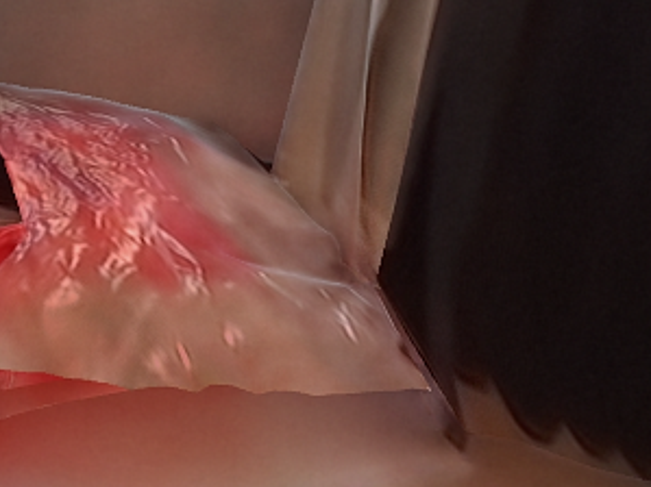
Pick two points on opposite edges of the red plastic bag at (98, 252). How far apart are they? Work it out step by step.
Physical size ≈ 24.0 cm
Endpoints: (87, 95), (108, 393)
Apparent size = √((108 − 87)² + (393 − 95)²) = 299 px
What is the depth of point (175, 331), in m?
0.583
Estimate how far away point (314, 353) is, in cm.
65.5
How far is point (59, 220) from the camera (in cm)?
59.5
